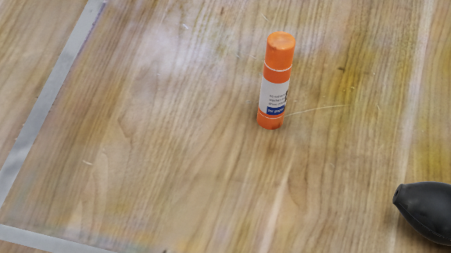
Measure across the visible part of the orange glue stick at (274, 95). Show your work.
True size: about 2.5 cm
Edges: (260, 93), (286, 97)
Size in the image = sqrt((286 - 260)^2 + (97 - 93)^2) = 26 px
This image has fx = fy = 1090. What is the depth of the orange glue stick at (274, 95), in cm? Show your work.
Distance = focal length * true size / size in the image = 1090 * 2.5 / 26 = 104.8 cm
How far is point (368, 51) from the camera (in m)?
1.155
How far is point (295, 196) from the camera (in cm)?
99.7
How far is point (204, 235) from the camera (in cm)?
95.7
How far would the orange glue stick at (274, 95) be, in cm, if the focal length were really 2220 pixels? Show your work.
Distance = focal length * true size / size in the image = 2220 * 2.5 / 26 = 213.5 cm
